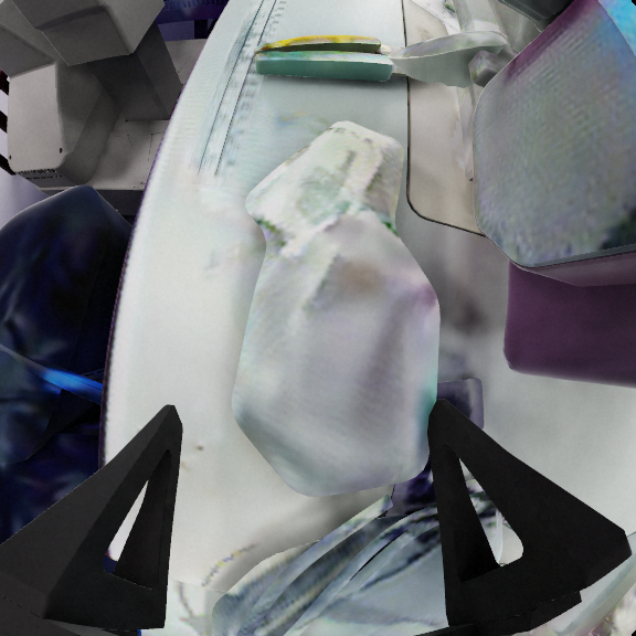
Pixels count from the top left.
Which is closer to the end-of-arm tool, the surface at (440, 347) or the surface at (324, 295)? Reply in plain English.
Out of the surface at (440, 347) and the surface at (324, 295), the TCP is closer to the surface at (324, 295).
